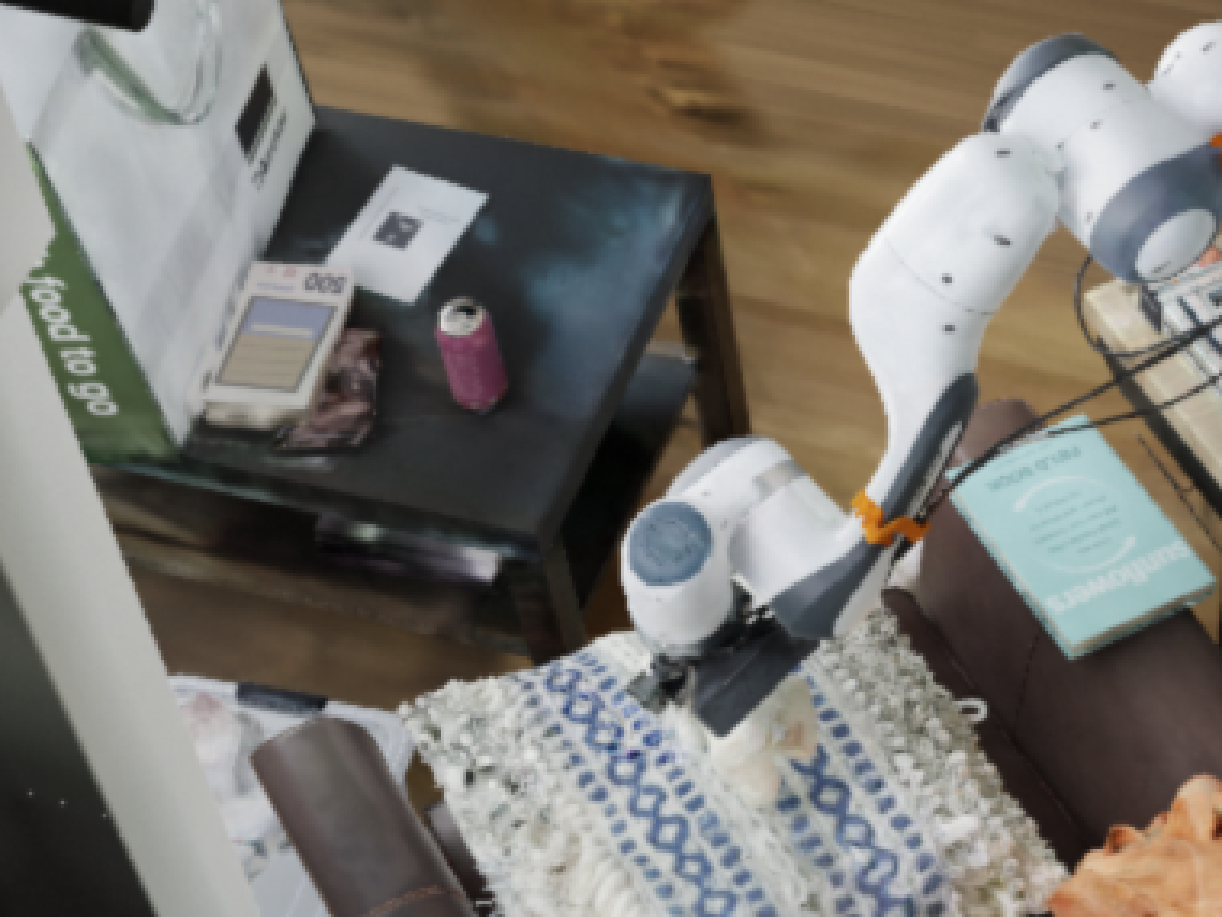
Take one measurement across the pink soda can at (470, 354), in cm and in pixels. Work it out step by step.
Actual size ≈ 12.7 cm
Edge pixels: (456, 299), (485, 408)
Size in pixels = √((485 - 456)² + (408 - 299)²) = 113 px
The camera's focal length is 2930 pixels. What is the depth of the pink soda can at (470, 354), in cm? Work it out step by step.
Distance = focal length · actual size / size in pixels = 2930 · 12.7 / 113 = 329.3 cm
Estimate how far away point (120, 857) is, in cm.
149.9
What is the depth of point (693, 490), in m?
2.35
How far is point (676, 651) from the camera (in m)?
2.46
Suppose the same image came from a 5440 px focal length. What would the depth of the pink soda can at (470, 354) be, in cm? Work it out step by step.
Distance = focal length · actual size / size in pixels = 5440 · 12.7 / 113 = 611.4 cm
